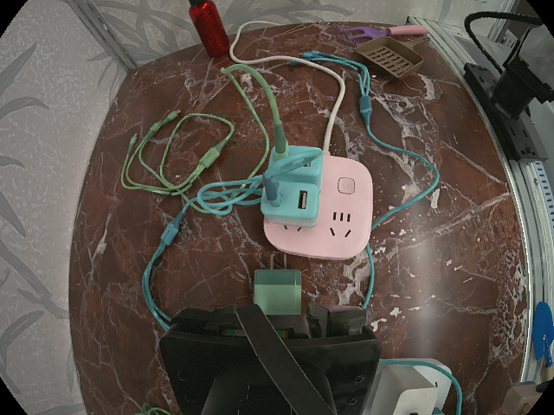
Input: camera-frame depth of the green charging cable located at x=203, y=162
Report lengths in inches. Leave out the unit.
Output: 9.9
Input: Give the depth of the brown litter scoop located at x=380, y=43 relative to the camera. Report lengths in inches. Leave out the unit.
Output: 11.3
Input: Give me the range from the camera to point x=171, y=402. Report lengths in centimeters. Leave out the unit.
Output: 18.0
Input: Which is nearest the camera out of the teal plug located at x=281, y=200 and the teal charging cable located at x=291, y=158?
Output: teal charging cable
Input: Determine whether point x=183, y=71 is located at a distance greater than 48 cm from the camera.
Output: no
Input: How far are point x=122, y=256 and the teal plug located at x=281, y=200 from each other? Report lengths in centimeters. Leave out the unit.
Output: 24.4
